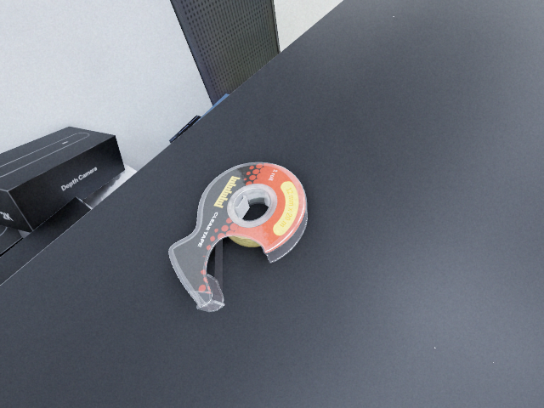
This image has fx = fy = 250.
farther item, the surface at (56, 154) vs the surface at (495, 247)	The surface at (56, 154).
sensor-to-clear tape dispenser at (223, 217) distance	14.8 cm.
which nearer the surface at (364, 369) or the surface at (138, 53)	The surface at (364, 369).
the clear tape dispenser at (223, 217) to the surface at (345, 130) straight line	11.6 cm.
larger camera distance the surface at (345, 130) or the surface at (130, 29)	The surface at (130, 29).
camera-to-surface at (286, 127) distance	20.7 cm.
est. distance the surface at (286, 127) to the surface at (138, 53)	50.6 cm.
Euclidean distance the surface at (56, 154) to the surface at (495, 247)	54.8 cm.
